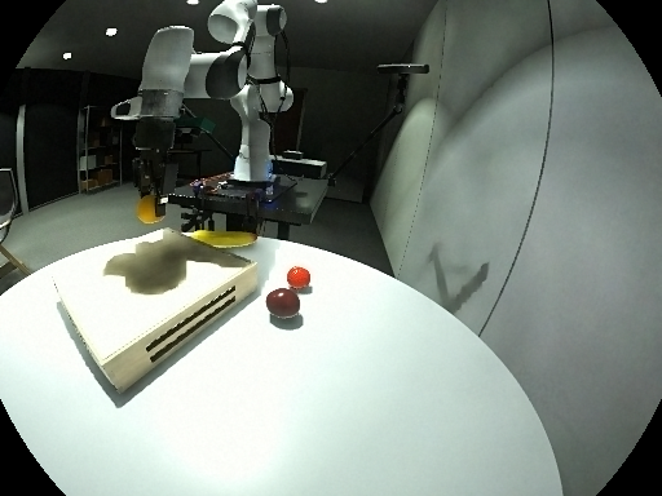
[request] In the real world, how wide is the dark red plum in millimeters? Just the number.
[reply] 51
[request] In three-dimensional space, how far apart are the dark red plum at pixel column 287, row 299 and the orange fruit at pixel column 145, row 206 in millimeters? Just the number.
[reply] 308
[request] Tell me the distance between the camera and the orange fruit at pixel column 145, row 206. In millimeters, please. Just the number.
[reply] 359
